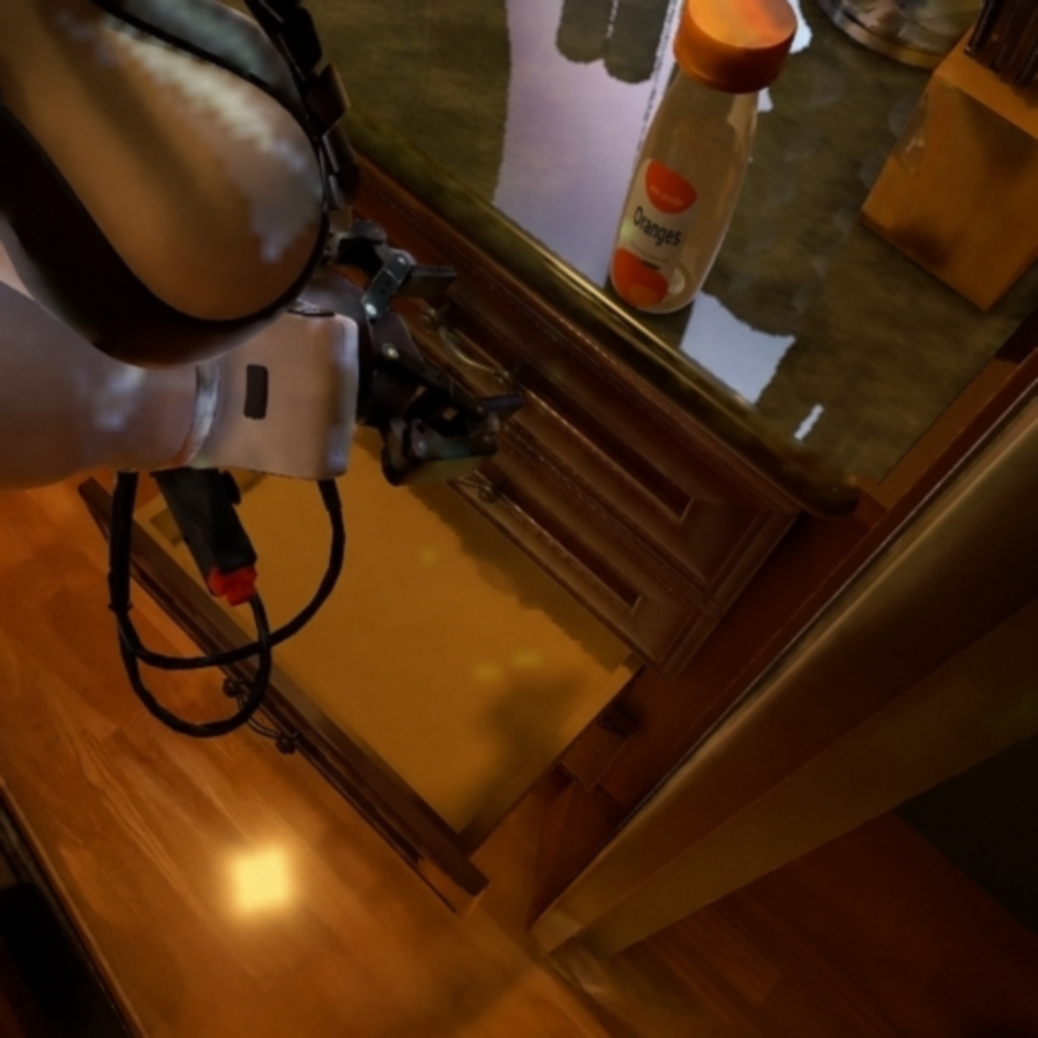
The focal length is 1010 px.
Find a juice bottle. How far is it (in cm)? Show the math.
Pixel: (660, 198)
Edges: (631, 179), (732, 211)
Size in the image = sqrt((732 - 631)^2 + (211 - 179)^2) = 106 px
Actual size ≈ 5.8 cm
Distance = focal length * actual size / size in the image = 1010 * 5.8 / 106 = 55.3 cm
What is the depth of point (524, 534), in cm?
90.8
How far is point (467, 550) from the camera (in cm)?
106.6
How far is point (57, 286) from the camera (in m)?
0.256
